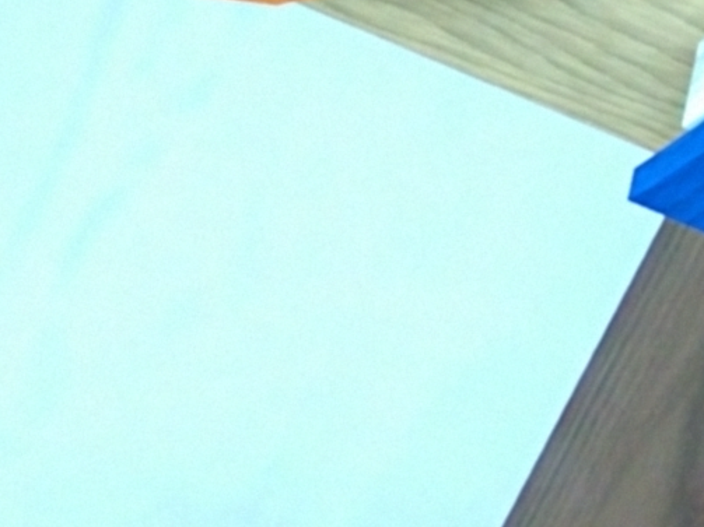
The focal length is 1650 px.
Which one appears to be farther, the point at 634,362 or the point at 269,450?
the point at 269,450

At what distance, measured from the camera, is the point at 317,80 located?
0.426m

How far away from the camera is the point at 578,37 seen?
0.208 meters

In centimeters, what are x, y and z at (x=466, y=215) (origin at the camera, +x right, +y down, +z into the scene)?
(3.1, -1.3, 44.3)

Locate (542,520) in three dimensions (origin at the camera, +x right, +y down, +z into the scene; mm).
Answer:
(53, 72, 454)

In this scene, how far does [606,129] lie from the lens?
22.8 cm

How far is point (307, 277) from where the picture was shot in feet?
1.465

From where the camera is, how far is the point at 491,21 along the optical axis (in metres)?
0.210

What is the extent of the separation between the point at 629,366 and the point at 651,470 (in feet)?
0.138

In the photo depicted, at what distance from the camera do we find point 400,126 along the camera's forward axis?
43.2 cm

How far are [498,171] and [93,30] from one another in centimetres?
11.1

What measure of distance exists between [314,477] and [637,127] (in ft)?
0.860

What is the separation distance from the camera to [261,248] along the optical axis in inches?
17.41

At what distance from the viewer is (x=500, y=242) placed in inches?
17.61

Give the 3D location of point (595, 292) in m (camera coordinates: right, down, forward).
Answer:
(0.068, 0.008, 0.455)

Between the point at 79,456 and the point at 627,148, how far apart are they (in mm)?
173

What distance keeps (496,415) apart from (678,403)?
0.079 m

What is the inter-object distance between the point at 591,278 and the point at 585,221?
0.057 ft

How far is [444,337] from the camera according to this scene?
0.457 meters
